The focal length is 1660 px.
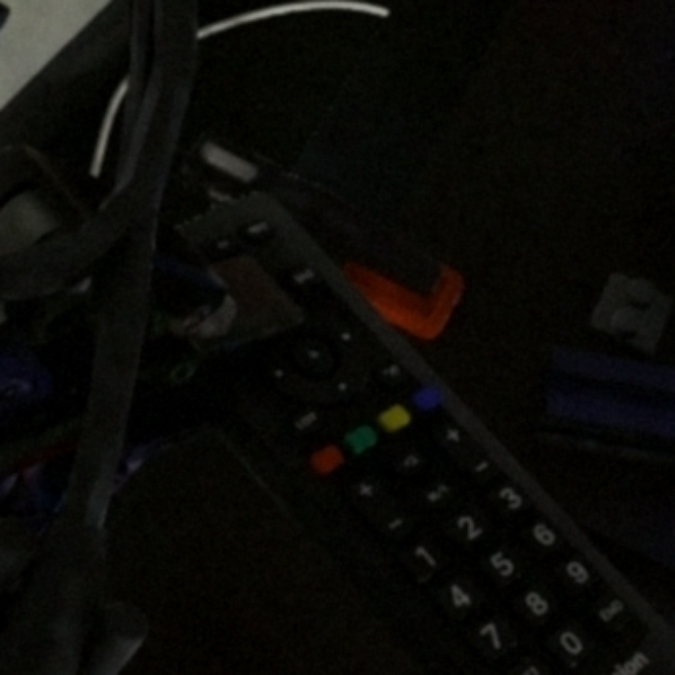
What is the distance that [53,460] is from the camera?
35.9 centimetres

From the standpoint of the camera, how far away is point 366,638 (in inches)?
20.93

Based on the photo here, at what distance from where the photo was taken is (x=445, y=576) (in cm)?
35.9

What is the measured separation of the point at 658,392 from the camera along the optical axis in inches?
21.30

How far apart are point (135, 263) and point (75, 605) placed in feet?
0.131

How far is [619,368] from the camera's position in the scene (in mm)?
537

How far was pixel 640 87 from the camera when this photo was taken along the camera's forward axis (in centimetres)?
61.6

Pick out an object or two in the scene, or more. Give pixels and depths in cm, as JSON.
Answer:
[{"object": "remote control", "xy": [527, 617], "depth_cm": 35.7}]

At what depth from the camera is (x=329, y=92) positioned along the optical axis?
5.161 feet

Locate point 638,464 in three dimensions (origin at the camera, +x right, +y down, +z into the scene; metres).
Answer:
(0.101, 0.043, 0.552)

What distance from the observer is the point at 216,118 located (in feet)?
5.082

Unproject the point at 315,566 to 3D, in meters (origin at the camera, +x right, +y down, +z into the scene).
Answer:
(-0.007, 0.074, 0.540)
